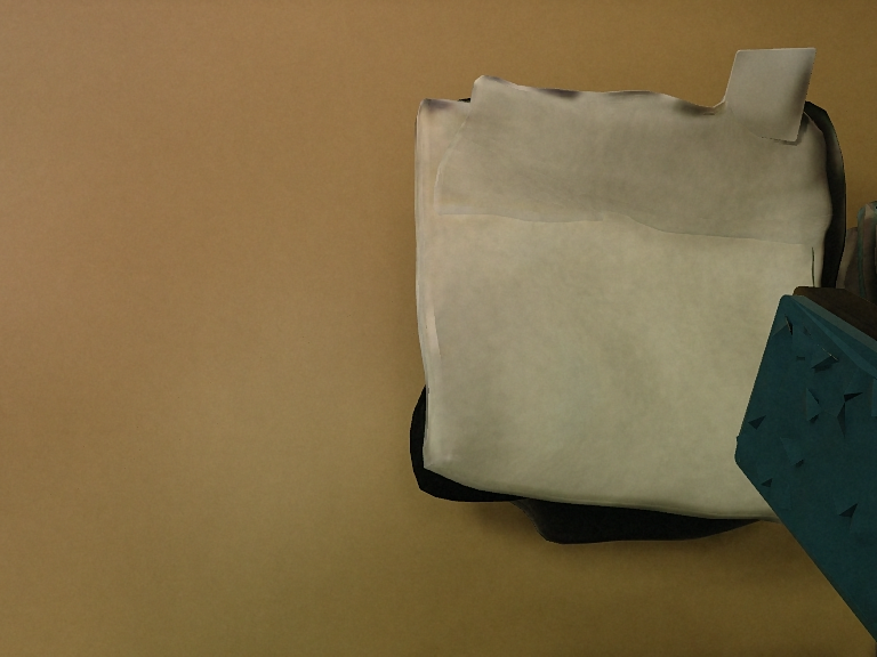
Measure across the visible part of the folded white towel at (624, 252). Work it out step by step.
Actual span ≈ 13.9 cm
Edges: (622, 91), (628, 507)
Apparent span = √((628 - 622)² + (507 - 91)²) = 416 px
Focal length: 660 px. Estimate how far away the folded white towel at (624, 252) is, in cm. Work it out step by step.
Depth = focal length × actual span / apparent span = 660 × 13.9 / 416 = 22.1 cm
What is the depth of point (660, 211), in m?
0.24
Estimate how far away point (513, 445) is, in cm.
21.6
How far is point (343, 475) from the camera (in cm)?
27.7
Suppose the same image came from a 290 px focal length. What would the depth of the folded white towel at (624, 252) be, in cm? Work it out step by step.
Depth = focal length × actual span / apparent span = 290 × 13.9 / 416 = 9.7 cm
